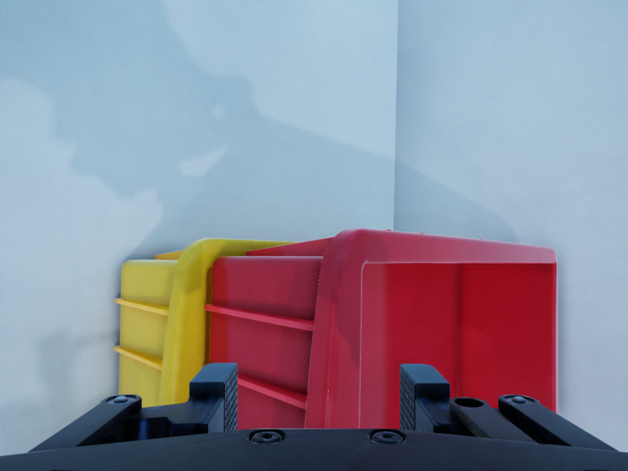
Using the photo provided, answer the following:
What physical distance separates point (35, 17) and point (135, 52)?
46 millimetres

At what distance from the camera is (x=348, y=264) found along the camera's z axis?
133mm

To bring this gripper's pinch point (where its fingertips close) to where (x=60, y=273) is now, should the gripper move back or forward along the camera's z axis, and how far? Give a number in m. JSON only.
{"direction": "forward", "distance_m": 0.100}

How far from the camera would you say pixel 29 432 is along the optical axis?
0.20 metres

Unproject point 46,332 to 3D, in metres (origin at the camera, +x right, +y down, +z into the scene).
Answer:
(-0.120, 0.044, 0.209)

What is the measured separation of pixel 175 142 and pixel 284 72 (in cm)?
10.3

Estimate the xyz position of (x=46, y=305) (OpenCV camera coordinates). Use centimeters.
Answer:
(-12.0, 3.2, 20.9)

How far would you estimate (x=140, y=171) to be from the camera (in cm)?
24.3

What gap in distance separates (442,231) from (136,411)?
341 mm

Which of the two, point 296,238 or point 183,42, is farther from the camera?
point 296,238

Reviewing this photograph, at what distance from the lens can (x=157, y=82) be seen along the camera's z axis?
25.1cm

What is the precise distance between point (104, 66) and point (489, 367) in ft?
1.00

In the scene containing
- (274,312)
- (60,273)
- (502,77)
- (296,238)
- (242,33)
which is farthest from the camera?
(502,77)

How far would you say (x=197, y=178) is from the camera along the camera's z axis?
0.882 ft

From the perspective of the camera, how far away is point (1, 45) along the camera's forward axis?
0.20 metres

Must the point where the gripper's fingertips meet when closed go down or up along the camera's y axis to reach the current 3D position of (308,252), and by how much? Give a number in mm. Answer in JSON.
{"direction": "up", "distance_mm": 35}

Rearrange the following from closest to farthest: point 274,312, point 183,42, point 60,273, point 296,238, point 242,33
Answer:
point 274,312 < point 60,273 < point 183,42 < point 242,33 < point 296,238

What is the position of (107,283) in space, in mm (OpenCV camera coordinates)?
(-101, 24, 230)

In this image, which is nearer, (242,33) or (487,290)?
(242,33)

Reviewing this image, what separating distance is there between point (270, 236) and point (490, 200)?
0.18 m

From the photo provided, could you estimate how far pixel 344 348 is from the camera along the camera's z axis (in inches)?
5.15

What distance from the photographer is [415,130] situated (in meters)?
0.42

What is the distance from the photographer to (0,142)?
19.7 cm

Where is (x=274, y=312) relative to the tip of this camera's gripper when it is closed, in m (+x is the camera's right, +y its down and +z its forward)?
(-0.015, -0.015, 0.045)

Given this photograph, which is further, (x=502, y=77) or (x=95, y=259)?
(x=502, y=77)

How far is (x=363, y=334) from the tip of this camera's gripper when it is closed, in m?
0.15
